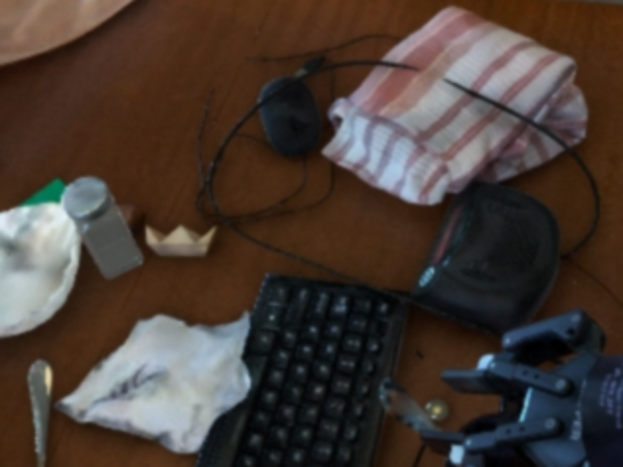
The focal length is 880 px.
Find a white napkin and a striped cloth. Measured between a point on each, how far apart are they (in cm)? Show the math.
White napkin: pixel (188, 369), depth ~ 76.1 cm
Striped cloth: pixel (452, 129), depth ~ 82.3 cm
Gap in the image plane ~ 31.9 cm
Depth gap = 82.3 - 76.1 = 6.2 cm
Total distance = sqrt(gap in the image plane**2 + depth gap**2) = sqrt(31.9**2 + 6.2**2) = 32.5 cm
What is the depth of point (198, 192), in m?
0.92
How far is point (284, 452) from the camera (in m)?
0.70
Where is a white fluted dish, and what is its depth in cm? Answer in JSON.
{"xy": [28, 253], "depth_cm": 89.5}
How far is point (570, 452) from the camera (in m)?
0.49
